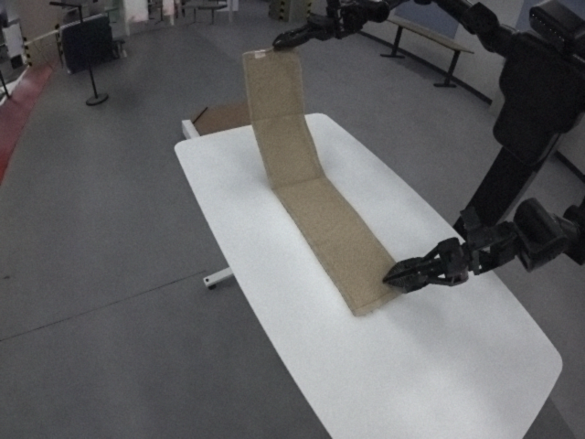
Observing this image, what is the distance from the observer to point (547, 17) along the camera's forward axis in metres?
0.387

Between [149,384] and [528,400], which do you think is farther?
[149,384]

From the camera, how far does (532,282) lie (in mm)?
1625

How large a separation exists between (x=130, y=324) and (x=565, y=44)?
1.844 meters

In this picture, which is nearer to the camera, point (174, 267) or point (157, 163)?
point (174, 267)

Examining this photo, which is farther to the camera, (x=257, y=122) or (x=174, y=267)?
(x=174, y=267)

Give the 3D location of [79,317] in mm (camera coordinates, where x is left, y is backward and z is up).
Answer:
(1076, -1178, -495)

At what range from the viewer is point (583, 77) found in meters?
0.404

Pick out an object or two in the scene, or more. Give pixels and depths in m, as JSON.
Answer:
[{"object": "beige towel", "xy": [366, 262], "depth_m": 0.651}]

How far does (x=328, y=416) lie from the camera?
1.394 ft

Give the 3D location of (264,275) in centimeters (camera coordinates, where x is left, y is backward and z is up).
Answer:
(5.7, -60.5, -11.6)

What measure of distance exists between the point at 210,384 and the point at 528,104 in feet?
4.911

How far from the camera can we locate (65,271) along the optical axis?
133.2cm

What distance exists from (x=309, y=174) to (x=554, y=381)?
87.7 cm

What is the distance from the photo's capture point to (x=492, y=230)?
473 mm

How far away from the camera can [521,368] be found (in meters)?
0.486

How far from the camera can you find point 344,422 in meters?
0.418

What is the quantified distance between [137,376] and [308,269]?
3.337 feet
